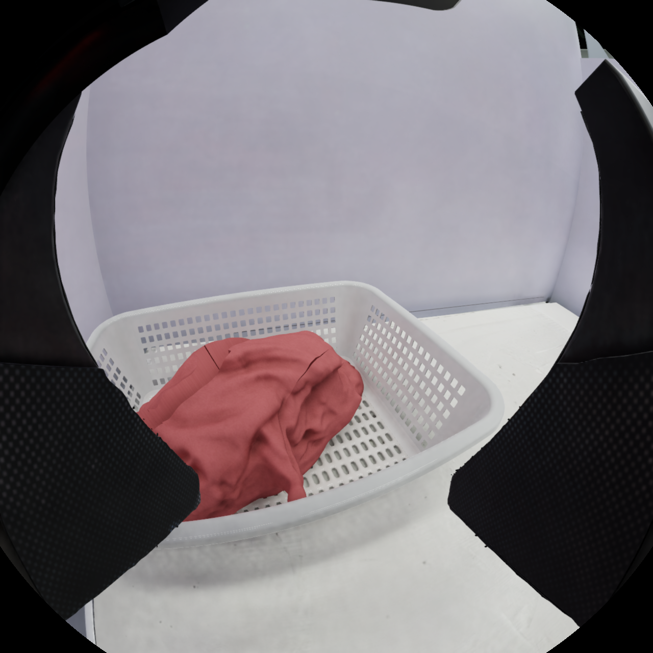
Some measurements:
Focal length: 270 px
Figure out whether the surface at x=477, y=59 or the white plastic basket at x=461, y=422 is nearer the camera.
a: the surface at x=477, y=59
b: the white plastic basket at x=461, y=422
b
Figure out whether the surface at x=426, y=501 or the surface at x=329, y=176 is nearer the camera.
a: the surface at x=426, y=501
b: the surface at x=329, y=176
a
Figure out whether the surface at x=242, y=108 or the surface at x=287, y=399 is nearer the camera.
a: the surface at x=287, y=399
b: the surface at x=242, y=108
a
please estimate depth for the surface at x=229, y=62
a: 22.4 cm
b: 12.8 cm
a
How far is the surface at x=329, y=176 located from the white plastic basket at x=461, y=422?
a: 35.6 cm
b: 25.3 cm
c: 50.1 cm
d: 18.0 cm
a
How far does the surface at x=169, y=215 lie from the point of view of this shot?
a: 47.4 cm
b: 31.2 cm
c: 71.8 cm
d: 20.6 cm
b
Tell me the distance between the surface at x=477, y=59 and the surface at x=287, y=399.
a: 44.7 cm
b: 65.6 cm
b
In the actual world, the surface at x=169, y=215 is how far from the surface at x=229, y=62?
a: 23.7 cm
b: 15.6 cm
a
